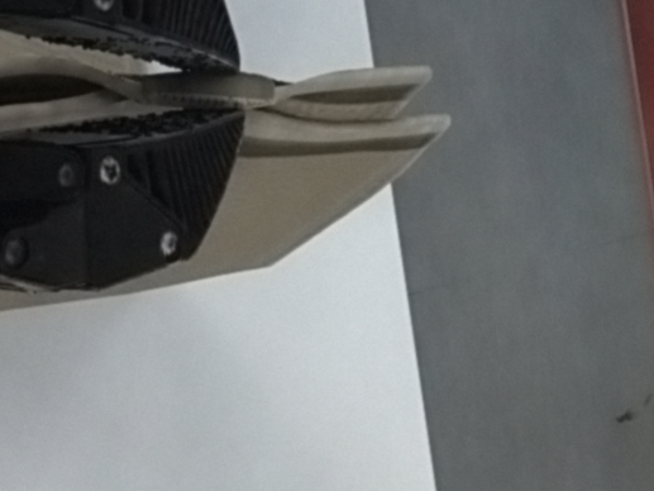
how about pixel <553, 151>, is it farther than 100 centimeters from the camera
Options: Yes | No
Yes
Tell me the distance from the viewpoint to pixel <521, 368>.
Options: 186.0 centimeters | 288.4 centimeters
186.0 centimeters
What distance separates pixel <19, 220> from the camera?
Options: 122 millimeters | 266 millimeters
122 millimeters
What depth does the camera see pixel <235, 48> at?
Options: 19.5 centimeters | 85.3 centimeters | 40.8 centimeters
19.5 centimeters
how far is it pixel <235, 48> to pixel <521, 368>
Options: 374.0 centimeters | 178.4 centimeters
178.4 centimeters
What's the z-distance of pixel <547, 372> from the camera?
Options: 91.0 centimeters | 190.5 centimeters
190.5 centimeters
